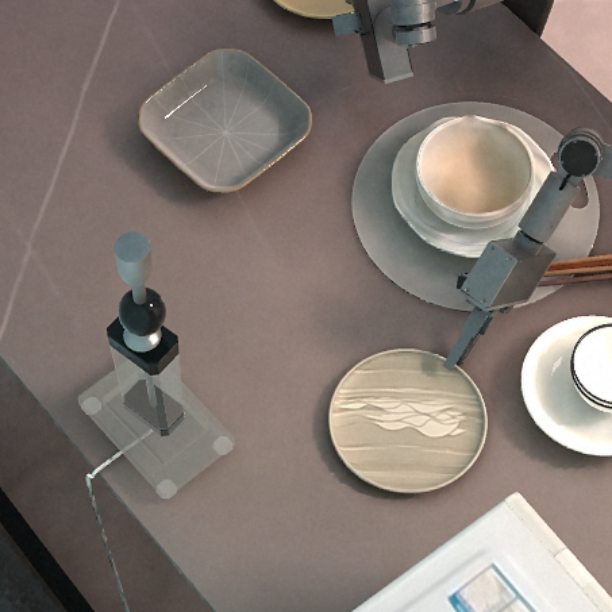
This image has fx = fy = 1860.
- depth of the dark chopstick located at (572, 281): 2.5 m
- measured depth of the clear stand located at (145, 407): 2.3 m
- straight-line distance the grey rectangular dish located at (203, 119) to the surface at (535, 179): 0.5 m
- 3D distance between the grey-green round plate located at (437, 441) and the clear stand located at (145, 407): 0.4 m
